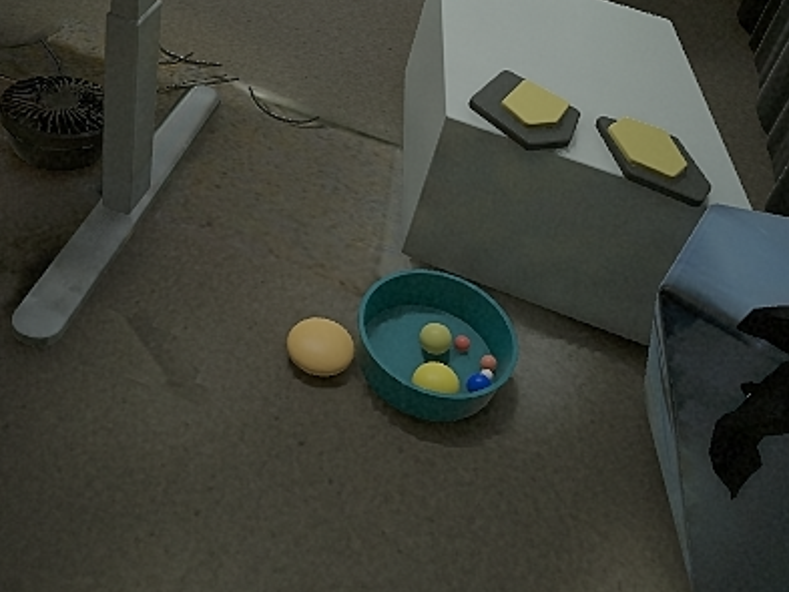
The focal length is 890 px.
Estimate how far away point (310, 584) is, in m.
1.051
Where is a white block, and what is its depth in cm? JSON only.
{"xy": [524, 89], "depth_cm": 134.6}
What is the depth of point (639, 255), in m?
1.332
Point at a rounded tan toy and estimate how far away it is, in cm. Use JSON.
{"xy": [328, 340], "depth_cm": 127.9}
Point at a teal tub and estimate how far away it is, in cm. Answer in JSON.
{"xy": [466, 306], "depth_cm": 138.5}
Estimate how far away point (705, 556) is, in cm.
107.6
